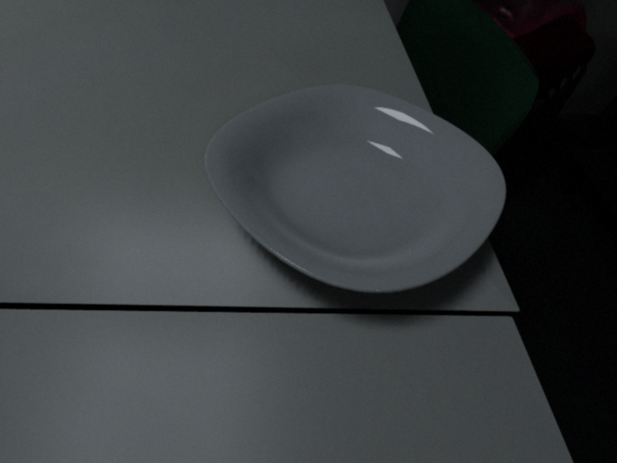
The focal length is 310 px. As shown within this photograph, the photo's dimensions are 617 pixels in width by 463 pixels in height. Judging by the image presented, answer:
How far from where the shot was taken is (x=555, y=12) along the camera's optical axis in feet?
2.768

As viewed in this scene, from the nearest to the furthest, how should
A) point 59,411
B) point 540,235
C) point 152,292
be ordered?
point 59,411
point 152,292
point 540,235

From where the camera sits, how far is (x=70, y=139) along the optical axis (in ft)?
0.983

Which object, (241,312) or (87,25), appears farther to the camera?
(87,25)

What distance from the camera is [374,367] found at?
0.613 ft

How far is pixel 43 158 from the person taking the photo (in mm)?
281

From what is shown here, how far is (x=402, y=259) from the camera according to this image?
20.2 centimetres

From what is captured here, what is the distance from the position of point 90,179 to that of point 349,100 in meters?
0.245

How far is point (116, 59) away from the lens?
0.400 m

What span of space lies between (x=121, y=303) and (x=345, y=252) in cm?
15.4

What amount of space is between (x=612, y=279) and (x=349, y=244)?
138.2 cm

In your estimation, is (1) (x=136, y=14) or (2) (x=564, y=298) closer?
(1) (x=136, y=14)

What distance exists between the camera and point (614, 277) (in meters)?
1.120

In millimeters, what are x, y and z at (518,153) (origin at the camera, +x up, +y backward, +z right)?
(310, -1237, 832)

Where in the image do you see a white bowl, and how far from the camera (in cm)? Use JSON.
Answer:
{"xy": [308, 204], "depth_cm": 25.8}

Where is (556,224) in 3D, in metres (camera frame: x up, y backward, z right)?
(0.028, -1.261, 1.000)

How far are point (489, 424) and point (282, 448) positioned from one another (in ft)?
0.374

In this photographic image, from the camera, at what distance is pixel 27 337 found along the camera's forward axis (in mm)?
187
